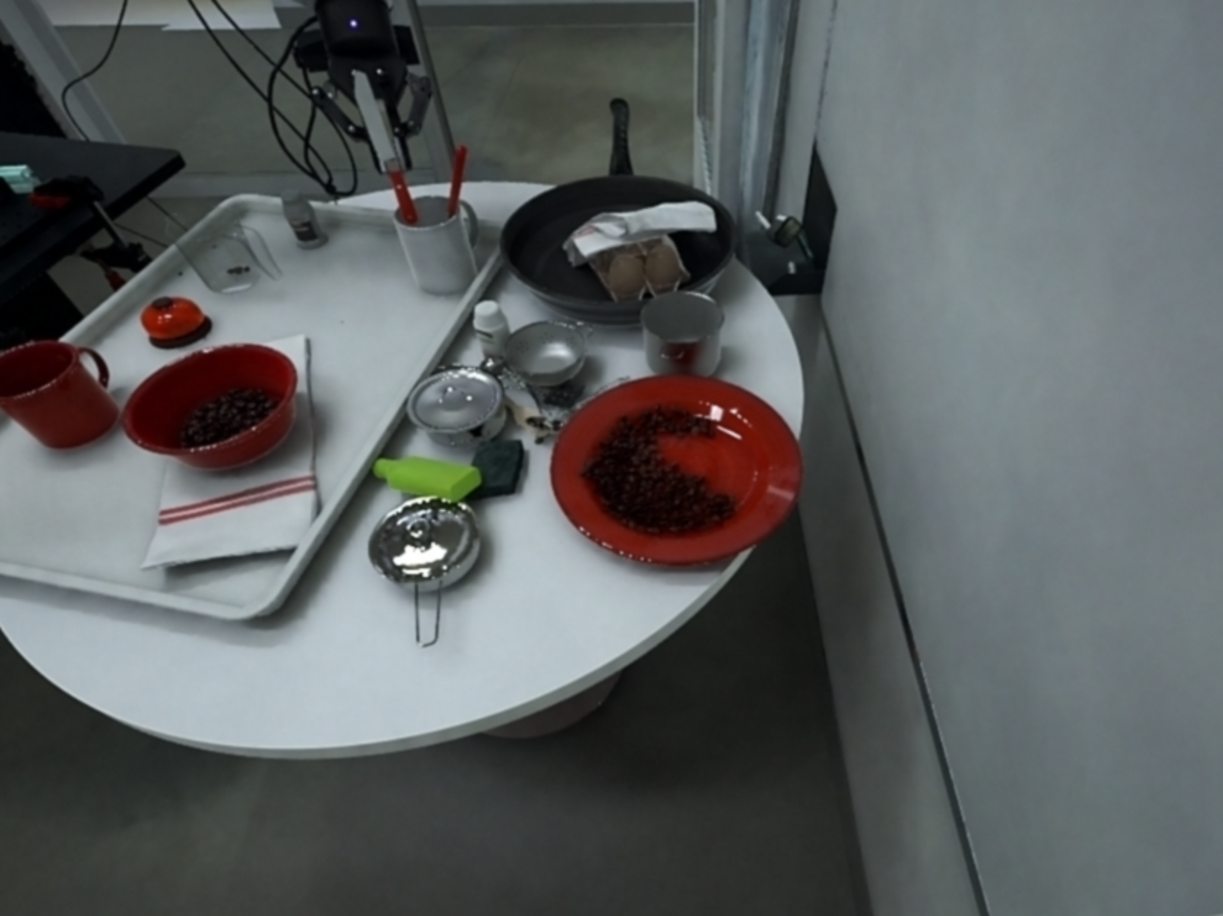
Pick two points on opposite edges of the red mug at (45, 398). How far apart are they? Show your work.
True size ~ 10.5 cm
Edge pixels: (23, 428), (85, 347)
Size in pixels = sqrt((85 - 23)**2 + (428 - 347)**2) = 102 px
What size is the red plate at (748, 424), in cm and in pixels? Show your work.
True size ~ 25.8 cm
Edge pixels: (549, 469), (803, 469)
Size in pixels = 803 - 549 = 254 px
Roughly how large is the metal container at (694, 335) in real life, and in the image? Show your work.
True size ~ 8.8 cm
Edge pixels: (643, 332), (721, 334)
Size in pixels = sqrt((721 - 643)**2 + (334 - 332)**2) = 78 px
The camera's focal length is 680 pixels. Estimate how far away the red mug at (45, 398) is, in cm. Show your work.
Depth = focal length * true size / size in pixels = 680 * 10.5 / 102 = 70.0 cm
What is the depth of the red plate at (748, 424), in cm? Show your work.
Depth = focal length * true size / size in pixels = 680 * 25.8 / 254 = 69.1 cm
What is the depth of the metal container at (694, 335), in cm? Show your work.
Depth = focal length * true size / size in pixels = 680 * 8.8 / 78 = 76.7 cm
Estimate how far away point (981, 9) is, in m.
0.567
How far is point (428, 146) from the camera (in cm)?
236.7
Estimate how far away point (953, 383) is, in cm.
64.6
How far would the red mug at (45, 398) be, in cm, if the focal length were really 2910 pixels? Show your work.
Depth = focal length * true size / size in pixels = 2910 * 10.5 / 102 = 299.6 cm
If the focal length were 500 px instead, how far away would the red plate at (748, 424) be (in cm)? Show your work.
Depth = focal length * true size / size in pixels = 500 * 25.8 / 254 = 50.8 cm
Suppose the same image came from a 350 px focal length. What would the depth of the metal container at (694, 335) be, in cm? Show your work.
Depth = focal length * true size / size in pixels = 350 * 8.8 / 78 = 39.5 cm
